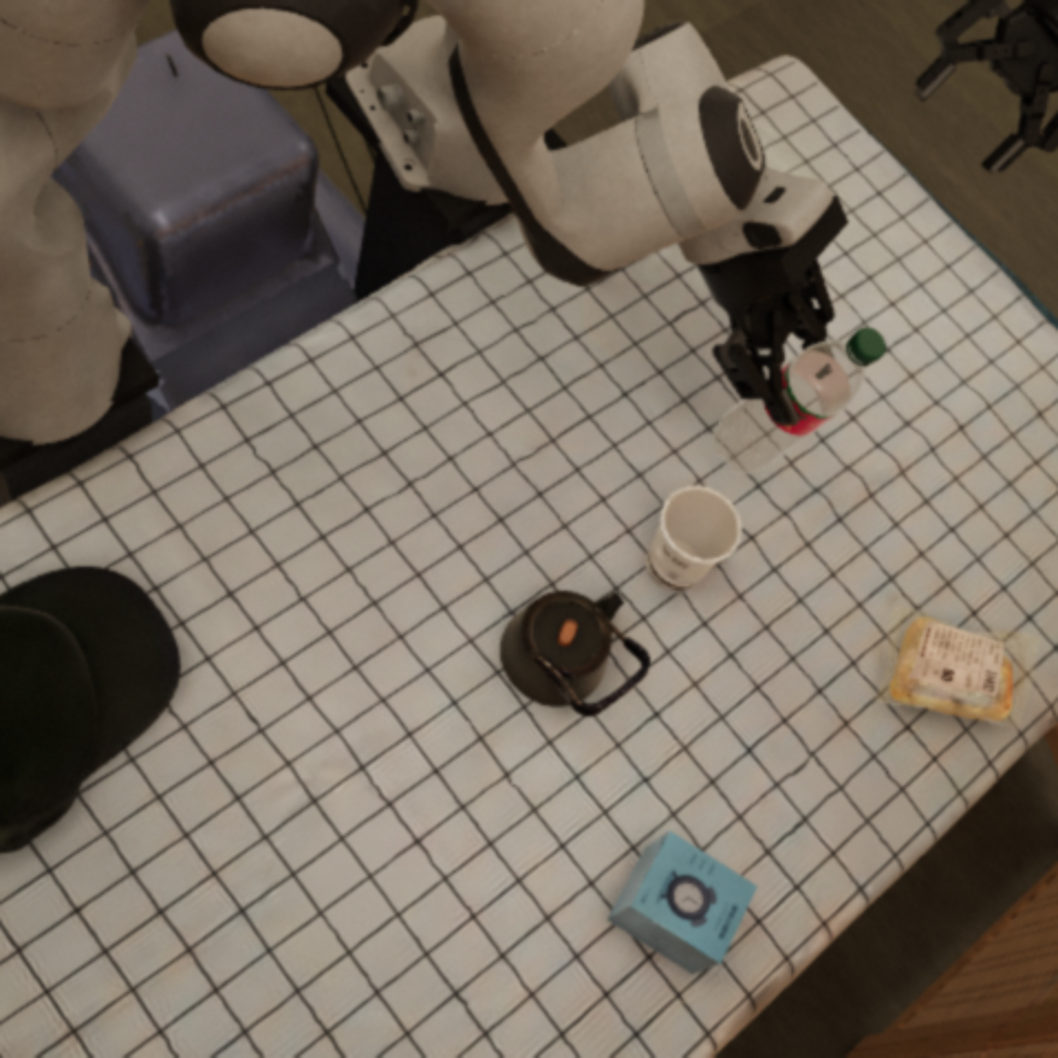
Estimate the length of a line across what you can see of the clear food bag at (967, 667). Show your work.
Actual size ≈ 13.8 cm
Edges: (888, 652), (1033, 680)
Apparent size = √((1033 − 888)² + (680 − 652)²) = 148 px
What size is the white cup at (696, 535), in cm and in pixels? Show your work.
Actual size ≈ 10.2 cm
Edges: (678, 592), (712, 489)
Apparent size = √((712 − 678)² + (592 − 489)²) = 108 px
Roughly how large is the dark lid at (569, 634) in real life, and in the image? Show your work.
Actual size ≈ 5.7 cm
Edges: (533, 634), (599, 634)
Apparent size = 599 − 533 = 66 px
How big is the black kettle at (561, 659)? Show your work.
Actual size ≈ 10.5 cm
Edges: (511, 684), (619, 631)
Apparent size = √((619 − 511)² + (684 − 631)²) = 120 px
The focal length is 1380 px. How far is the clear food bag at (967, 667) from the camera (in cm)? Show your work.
Distance = focal length × actual size ÷ apparent size = 1380 × 13.8 ÷ 148 = 128.7 cm
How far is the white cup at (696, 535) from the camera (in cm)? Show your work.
Distance = focal length × actual size ÷ apparent size = 1380 × 10.2 ÷ 108 = 130.3 cm
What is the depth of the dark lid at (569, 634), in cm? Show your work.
Distance = focal length × actual size ÷ apparent size = 1380 × 5.7 ÷ 66 = 119.2 cm
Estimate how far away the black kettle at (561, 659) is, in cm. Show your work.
Distance = focal length × actual size ÷ apparent size = 1380 × 10.5 ÷ 120 = 120.8 cm
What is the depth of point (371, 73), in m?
1.408
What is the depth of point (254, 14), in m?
0.648
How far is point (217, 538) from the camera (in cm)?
119.6
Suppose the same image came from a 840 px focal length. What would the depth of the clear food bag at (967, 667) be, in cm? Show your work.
Distance = focal length × actual size ÷ apparent size = 840 × 13.8 ÷ 148 = 78.3 cm
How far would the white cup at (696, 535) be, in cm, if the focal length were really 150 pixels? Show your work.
Distance = focal length × actual size ÷ apparent size = 150 × 10.2 ÷ 108 = 14.2 cm
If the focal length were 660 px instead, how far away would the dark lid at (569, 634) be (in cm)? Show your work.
Distance = focal length × actual size ÷ apparent size = 660 × 5.7 ÷ 66 = 57.0 cm
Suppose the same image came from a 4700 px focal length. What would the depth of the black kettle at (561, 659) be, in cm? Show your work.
Distance = focal length × actual size ÷ apparent size = 4700 × 10.5 ÷ 120 = 411.2 cm
